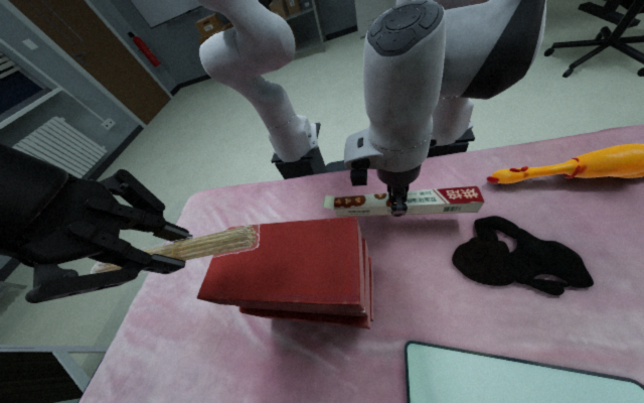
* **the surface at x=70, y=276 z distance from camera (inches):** 6.4
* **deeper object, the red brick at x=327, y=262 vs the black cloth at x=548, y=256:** black cloth
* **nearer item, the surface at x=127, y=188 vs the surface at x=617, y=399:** surface at x=127, y=188
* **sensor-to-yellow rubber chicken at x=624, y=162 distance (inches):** 14.9
